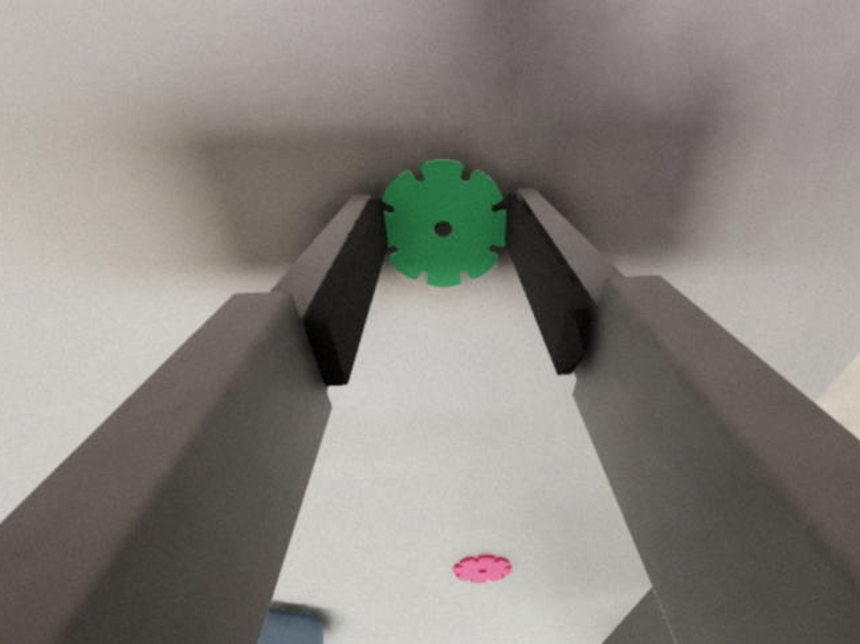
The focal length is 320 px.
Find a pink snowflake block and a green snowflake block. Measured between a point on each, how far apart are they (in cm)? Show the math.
Pink snowflake block: at (476, 573), depth ~ 18.3 cm
Green snowflake block: at (422, 219), depth ~ 7.9 cm
Gap in the image plane ~ 18.6 cm
Depth gap = 18.3 - 7.9 = 10.4 cm
Distance = sqrt(gap in the image plane**2 + depth gap**2) = sqrt(18.6**2 + 10.4**2) = 21.3 cm
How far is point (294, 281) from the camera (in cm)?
4.5
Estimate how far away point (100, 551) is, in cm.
1.6
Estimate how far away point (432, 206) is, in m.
0.08
